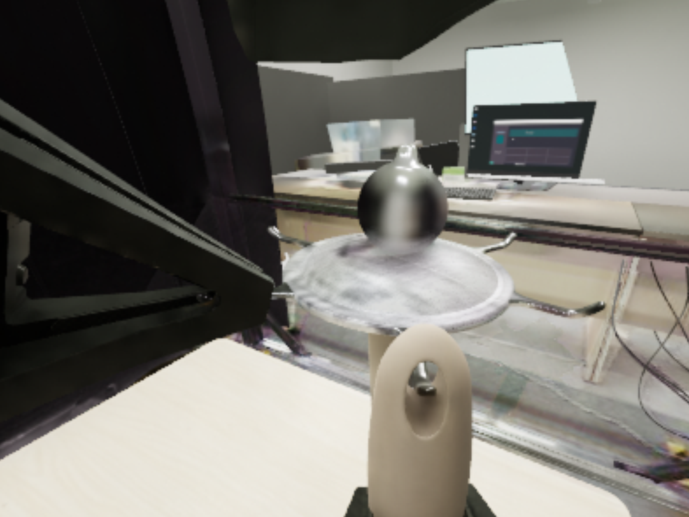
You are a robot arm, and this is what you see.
[INFO] the spot at 198,421 distance from viewpoint: 577mm
[INFO] farther from camera (the utensil stand at 405,251 vs the spot at 453,354): the utensil stand at 405,251
[INFO] 3D dist the spot at 370,479 to the utensil stand at 405,251: 72mm
[INFO] the spot at 211,356 depth: 752mm
[INFO] Euclidean the spot at 67,197–the spot at 242,435: 563mm
[INFO] distance from camera to the spot at 395,321: 95mm
[INFO] lens-to-spot at 370,479 distance: 72mm
[INFO] d_depth(the spot at 242,435, the spot at 67,197): 465mm
